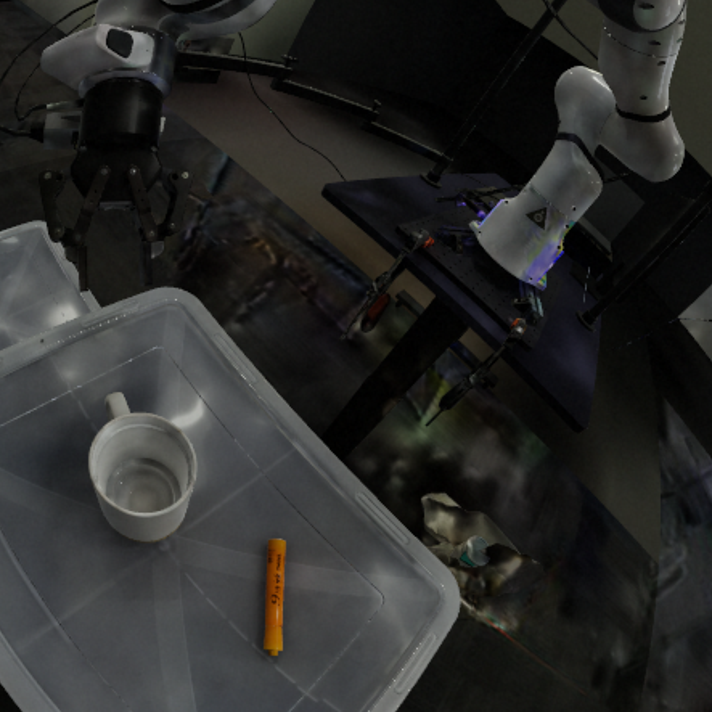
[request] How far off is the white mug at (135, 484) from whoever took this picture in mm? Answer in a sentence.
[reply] That's 354 mm.
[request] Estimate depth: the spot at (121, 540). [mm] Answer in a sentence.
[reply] It's 329 mm away.
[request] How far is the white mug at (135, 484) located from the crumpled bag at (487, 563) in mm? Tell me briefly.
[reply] About 1114 mm apart.
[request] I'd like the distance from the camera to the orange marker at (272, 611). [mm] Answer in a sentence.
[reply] I'd estimate 339 mm.
